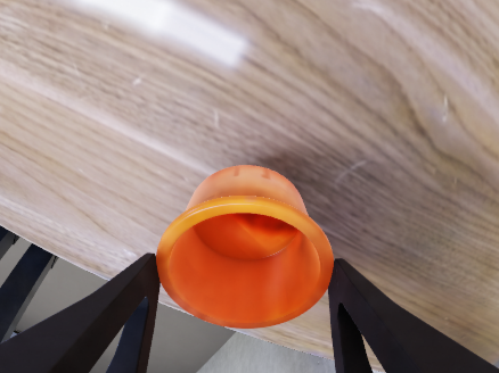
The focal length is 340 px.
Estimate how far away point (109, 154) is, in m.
0.163
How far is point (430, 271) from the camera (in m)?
0.200
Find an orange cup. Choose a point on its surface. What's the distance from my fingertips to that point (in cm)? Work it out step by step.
Where the fingertips would meet: at (244, 271), depth ~ 11.1 cm
Orange cup: at (277, 265), depth ~ 14.3 cm
Ahead = object depth - fingertip depth = 14.3 - 11.1 = 3.2 cm
Right of the fingertips ~ 1.4 cm
Down from the fingertips ~ 0.4 cm
Distance = sqrt(ahead**2 + right**2 + down**2) = sqrt(3.2**2 + 1.4**2 + 0.4**2) = 3.5 cm
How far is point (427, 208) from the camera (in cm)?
17.4
